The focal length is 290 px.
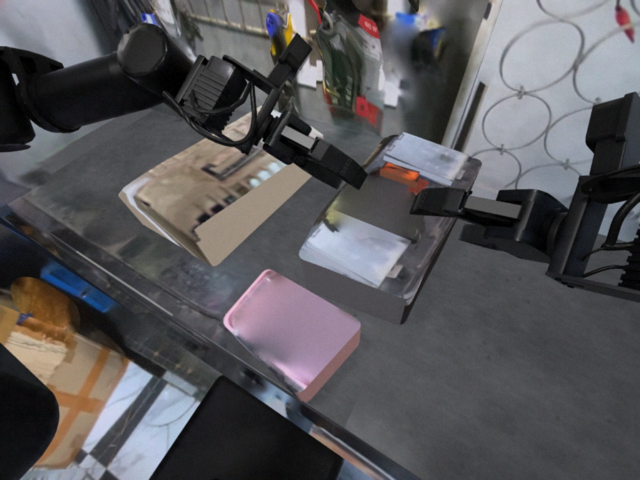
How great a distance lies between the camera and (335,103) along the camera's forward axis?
72.1 cm

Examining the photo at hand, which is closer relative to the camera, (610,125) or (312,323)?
(610,125)

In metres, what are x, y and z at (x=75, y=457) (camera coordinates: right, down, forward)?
(-0.905, 0.805, 1.080)

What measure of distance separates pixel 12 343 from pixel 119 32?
98.3 cm

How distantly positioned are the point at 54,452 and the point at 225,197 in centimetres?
119.6

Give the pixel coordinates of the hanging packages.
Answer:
(350, 47)

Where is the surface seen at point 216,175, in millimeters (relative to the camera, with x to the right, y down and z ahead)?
(-201, -126, 567)

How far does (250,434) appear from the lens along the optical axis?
41.15 inches

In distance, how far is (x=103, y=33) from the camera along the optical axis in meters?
0.801

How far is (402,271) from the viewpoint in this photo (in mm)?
410

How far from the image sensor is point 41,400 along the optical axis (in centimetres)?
23.2

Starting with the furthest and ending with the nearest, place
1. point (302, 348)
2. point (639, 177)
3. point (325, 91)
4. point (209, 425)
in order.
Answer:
point (209, 425) > point (325, 91) > point (302, 348) > point (639, 177)

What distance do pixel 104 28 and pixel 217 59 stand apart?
26.67 inches

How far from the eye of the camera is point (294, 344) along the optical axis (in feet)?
1.260

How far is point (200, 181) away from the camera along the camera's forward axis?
55.6cm

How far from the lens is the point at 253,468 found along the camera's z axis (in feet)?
3.235

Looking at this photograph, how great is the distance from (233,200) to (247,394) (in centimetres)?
90.5

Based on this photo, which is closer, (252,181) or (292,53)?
(292,53)
